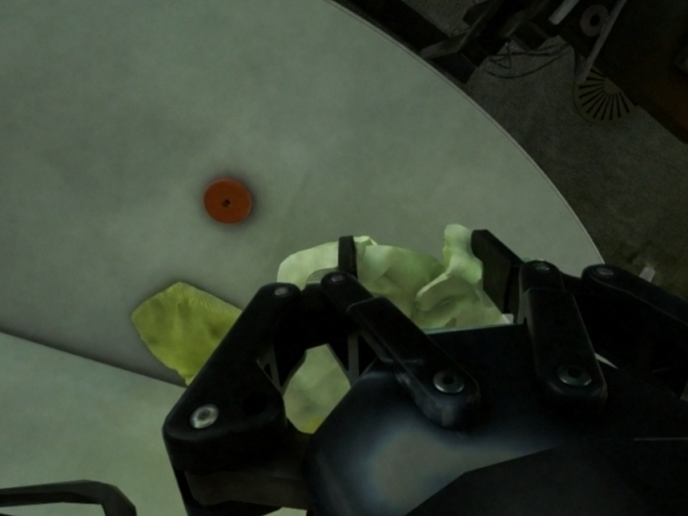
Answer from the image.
[INFO] the orange disc approach depth from the fingertips: 13.3 centimeters
[INFO] side offset from the jaws to the washer: 14.2 centimeters right
[INFO] fingers to the washer forward along the tool axis: 12.6 centimeters
[INFO] TCP lateral offset to the orange disc: 12.9 centimeters left
